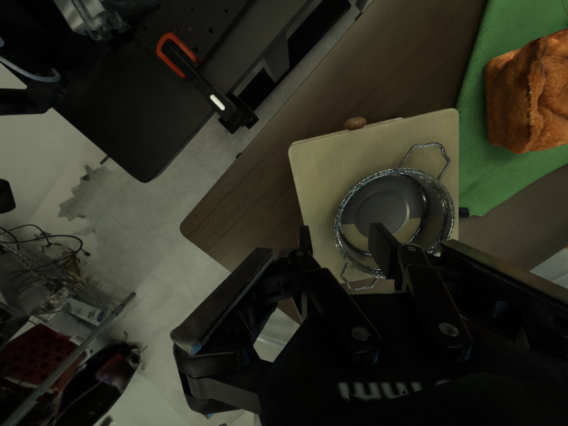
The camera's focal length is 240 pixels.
Between the surface at (x=96, y=4) and the surface at (x=246, y=419), the one that lies farther from the camera is the surface at (x=246, y=419).
The distance of the silver pot seen at (x=390, y=196) from the surface at (x=532, y=397) is about 20.2 centimeters.
From the lens, the silver pot seen at (x=390, y=196) is about 21.9 centimeters away.
Of the surface at (x=522, y=308) and the surface at (x=29, y=212), the more distant from the viewpoint is the surface at (x=29, y=212).
The camera is separated from the surface at (x=182, y=179) by 107.7 centimeters.
Along the camera's viewing axis, the surface at (x=532, y=397) is 3.2 centimeters out.
